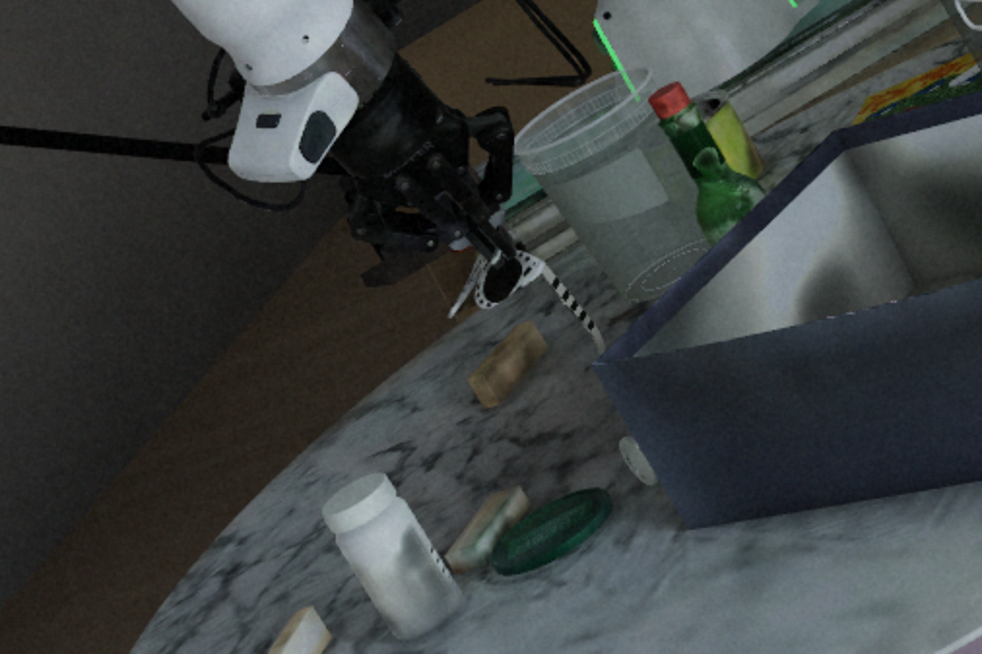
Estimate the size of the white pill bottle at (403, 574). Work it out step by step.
Real size ~ 7.9 cm
Edges: (369, 520), (436, 627)
Size in the image = sqrt((436 - 369)**2 + (627 - 520)**2) = 126 px
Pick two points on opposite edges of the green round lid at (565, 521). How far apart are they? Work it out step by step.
Real size ~ 8.6 cm
Edges: (493, 570), (609, 493)
Size in the image = sqrt((609 - 493)**2 + (570 - 493)**2) = 139 px
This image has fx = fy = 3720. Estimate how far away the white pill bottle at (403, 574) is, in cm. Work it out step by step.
Depth = focal length * real size / size in the image = 3720 * 7.9 / 126 = 233.2 cm
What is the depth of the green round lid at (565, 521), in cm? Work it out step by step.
Depth = focal length * real size / size in the image = 3720 * 8.6 / 139 = 230.2 cm
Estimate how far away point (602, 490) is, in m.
2.305
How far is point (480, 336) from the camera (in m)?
2.771
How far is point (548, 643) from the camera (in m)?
2.144
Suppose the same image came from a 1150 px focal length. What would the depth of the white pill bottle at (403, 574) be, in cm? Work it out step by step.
Depth = focal length * real size / size in the image = 1150 * 7.9 / 126 = 72.1 cm
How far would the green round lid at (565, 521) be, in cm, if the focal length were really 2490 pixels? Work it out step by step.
Depth = focal length * real size / size in the image = 2490 * 8.6 / 139 = 154.1 cm
